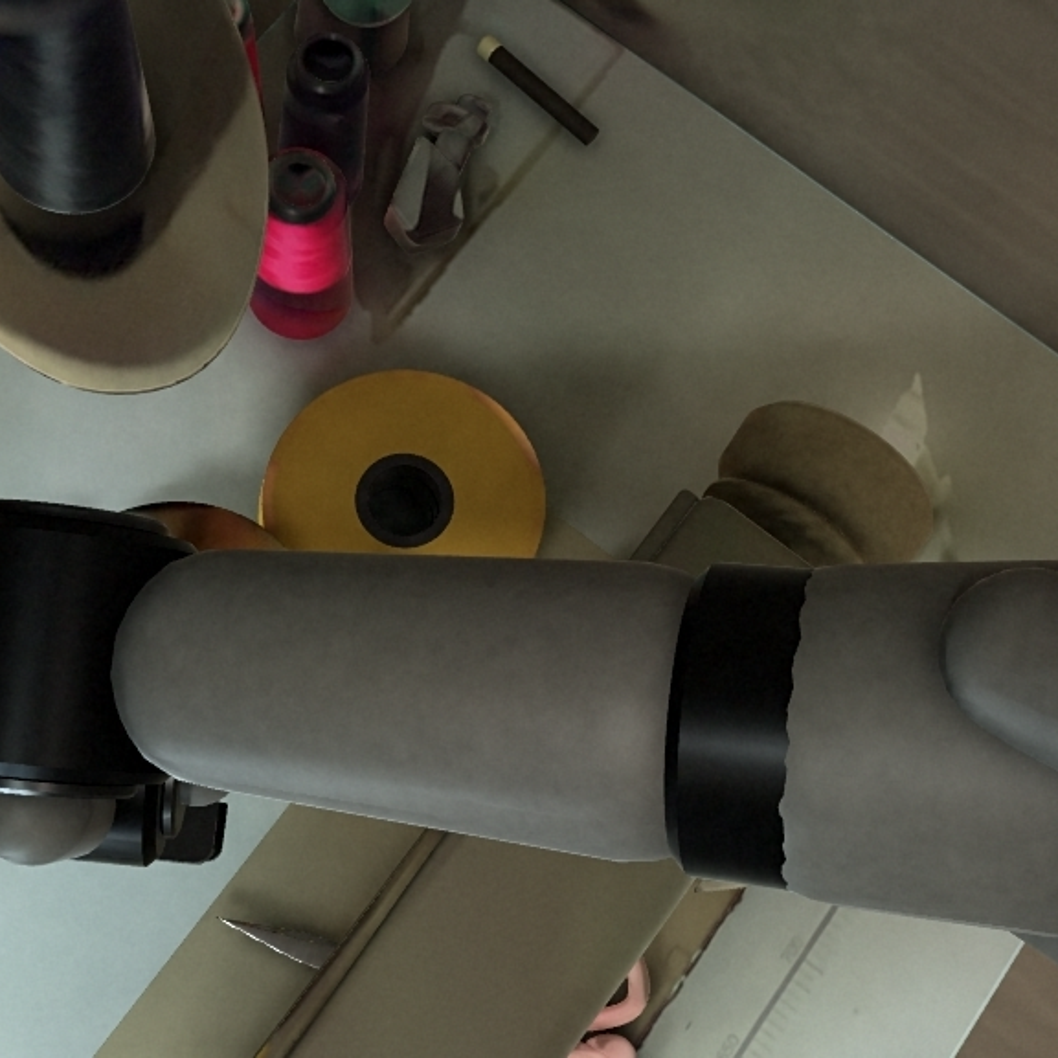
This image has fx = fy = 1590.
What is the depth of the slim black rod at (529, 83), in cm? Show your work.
Real size ≈ 7.5 cm
Endpoints: (479, 40), (593, 139)
Size in the image = sqrt((593 - 479)^2 + (139 - 40)^2) = 151 px
Depth = focal length * real size / size in the image = 1590 * 7.5 / 151 = 79.0 cm
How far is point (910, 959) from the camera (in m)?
0.696
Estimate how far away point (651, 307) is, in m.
0.765
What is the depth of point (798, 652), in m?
0.292
